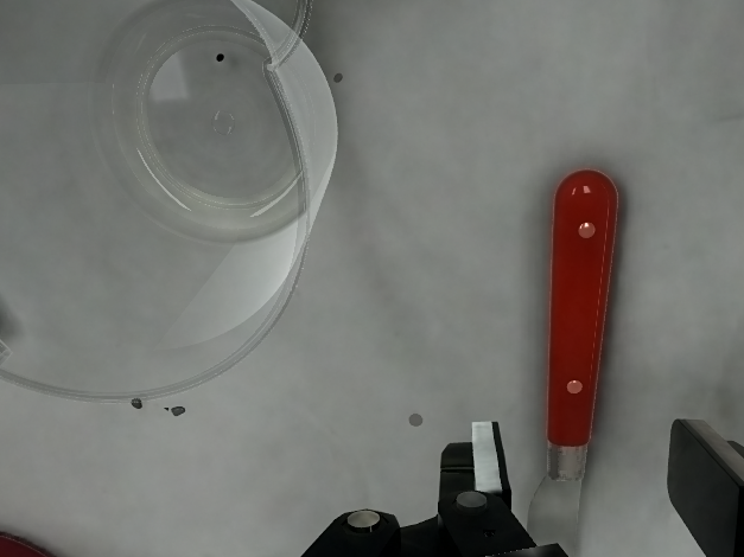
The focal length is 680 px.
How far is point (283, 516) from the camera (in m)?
0.240
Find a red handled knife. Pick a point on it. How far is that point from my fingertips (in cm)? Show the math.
Where the fingertips would meet: at (582, 457), depth ≈ 16.6 cm
Red handled knife: at (582, 270), depth ≈ 19.4 cm
Ahead = object depth − fingertip depth = 19.4 − 16.6 = 2.8 cm
Right of the fingertips ≈ 0.6 cm
Down from the fingertips ≈ -4.7 cm
Straight-line distance = √(ahead² + right² + down²) = √(2.8² + 0.6² + (-4.7)²) = 5.5 cm
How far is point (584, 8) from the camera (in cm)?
17.9
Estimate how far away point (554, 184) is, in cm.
19.6
